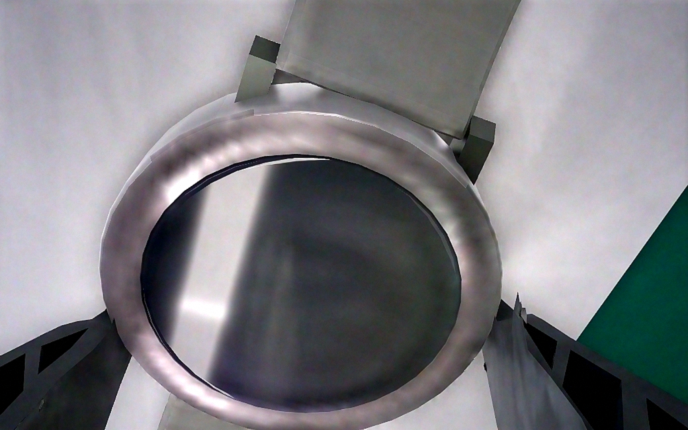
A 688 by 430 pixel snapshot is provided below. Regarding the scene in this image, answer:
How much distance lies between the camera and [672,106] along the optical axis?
0.234 ft

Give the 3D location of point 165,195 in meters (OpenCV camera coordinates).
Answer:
(-0.019, -0.002, 0.062)

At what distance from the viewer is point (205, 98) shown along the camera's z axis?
7.1 centimetres

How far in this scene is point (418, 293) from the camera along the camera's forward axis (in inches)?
2.67

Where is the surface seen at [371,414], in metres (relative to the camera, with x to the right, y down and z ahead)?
(0.004, 0.026, 0.078)

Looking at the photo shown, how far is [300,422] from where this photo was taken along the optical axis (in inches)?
3.09

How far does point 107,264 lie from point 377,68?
37 mm

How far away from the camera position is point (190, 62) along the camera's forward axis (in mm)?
69

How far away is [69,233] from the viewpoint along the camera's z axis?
81 mm

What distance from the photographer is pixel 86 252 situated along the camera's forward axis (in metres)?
0.082

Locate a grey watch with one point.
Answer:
(354, 264)

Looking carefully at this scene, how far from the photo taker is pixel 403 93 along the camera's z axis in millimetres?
62

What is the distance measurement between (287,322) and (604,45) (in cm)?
4.9
